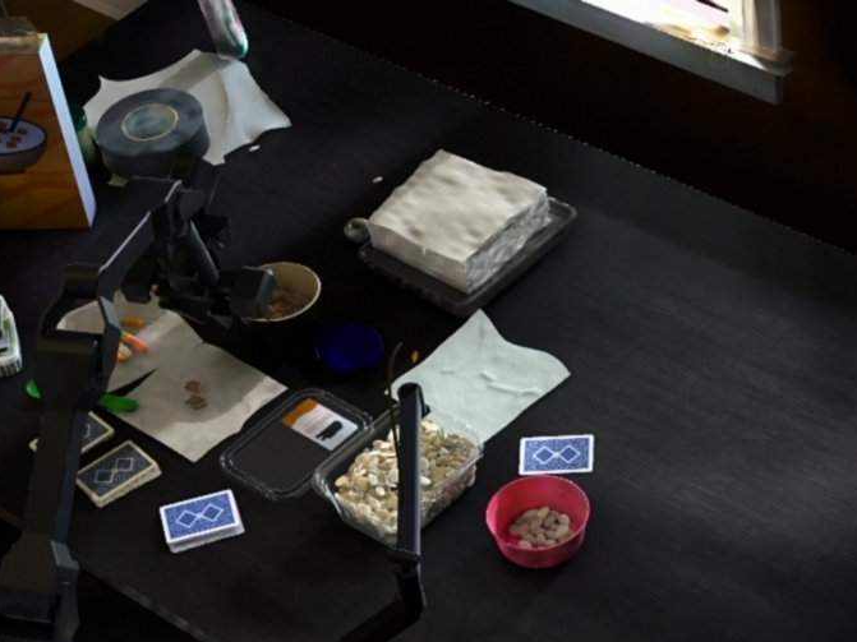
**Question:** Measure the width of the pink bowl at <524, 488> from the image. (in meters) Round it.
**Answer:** ~0.1 meters

